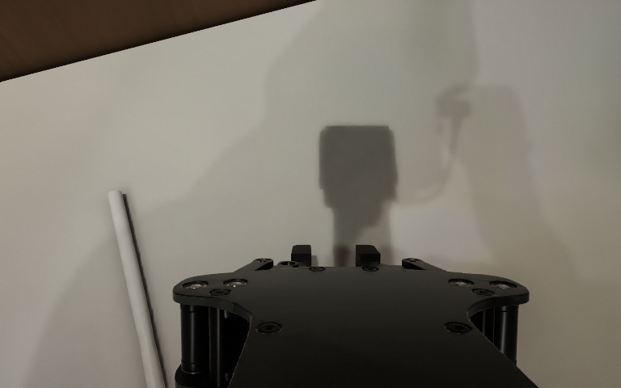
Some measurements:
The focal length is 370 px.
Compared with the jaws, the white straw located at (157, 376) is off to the left.
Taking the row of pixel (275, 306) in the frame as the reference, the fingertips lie above it.
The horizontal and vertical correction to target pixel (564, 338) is 12.0 cm to the right and 4.4 cm down.
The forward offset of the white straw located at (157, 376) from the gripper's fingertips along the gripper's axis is 0.7 cm.
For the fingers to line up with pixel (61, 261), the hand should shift 14.9 cm to the left.
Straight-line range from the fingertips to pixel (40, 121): 22.5 cm.
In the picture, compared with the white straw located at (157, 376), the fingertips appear higher.
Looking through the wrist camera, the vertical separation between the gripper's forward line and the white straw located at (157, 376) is 5.5 cm down.
